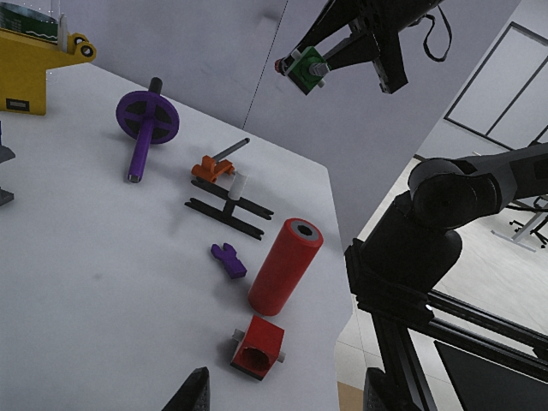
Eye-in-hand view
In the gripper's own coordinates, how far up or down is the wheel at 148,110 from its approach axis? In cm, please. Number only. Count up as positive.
14.7
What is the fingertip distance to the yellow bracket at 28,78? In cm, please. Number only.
38.9
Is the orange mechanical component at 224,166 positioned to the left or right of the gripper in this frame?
left
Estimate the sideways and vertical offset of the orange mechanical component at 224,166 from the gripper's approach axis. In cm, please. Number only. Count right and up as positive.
(-7.0, 8.0)
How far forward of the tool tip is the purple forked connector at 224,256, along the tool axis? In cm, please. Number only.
14.0
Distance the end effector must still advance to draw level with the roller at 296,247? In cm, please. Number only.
8.0
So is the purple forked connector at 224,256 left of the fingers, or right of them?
left
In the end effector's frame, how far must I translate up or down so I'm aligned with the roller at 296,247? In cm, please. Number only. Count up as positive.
3.2
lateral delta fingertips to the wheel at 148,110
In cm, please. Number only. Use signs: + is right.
-15.4
